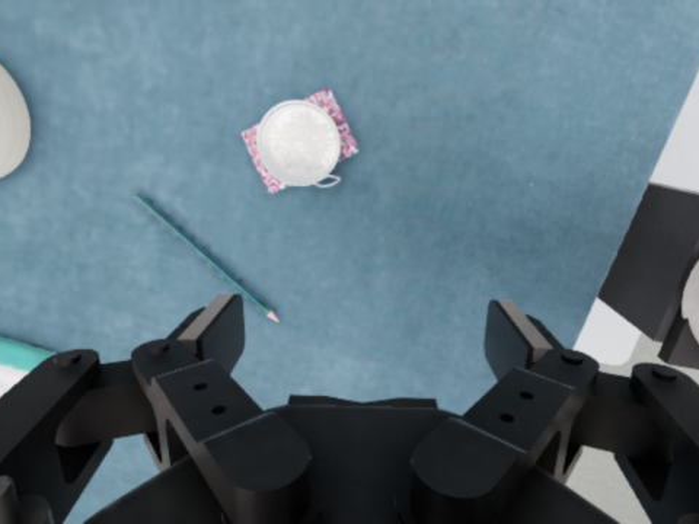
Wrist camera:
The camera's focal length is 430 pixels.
(1) Work out how far the pencil located at 235,281 is from the camera's viewpoint.
Solution: Approximately 15.6 in.
(2) Depth check: which is nearer the camera, the point at 578,133 or the point at 667,256?
Solution: The closer one is the point at 578,133.
(3) How far would I have to move to get from the point at 48,104 to the pencil located at 235,281 in a straight line?
Solution: Just about 8.3 in.
(4) What depth would a depth sensor at the camera report for the point at 48,104?
Solution: It's roughly 14.3 in from the lens.
(5) i need the depth for the point at 274,200
Solution: 14.9 in from the camera.
(6) Are the camera and the point at 112,328 separated by more than 40 in? True or false?
Solution: false
